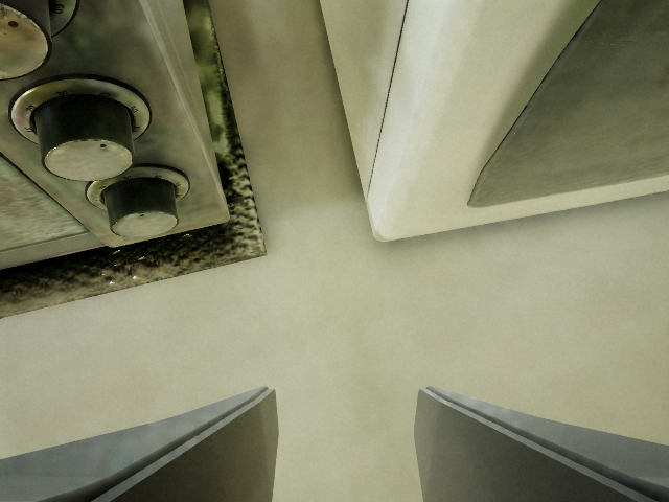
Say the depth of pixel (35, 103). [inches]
The camera is 6.8 in from pixel (35, 103).
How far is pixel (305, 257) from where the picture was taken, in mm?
About 339 mm.
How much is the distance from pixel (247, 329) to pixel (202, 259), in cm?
Looks like 5.2 cm.
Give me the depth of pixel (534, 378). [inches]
Looks like 12.6 in.
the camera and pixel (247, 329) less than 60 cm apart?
Yes
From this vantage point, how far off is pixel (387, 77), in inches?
Estimated at 8.5 in.
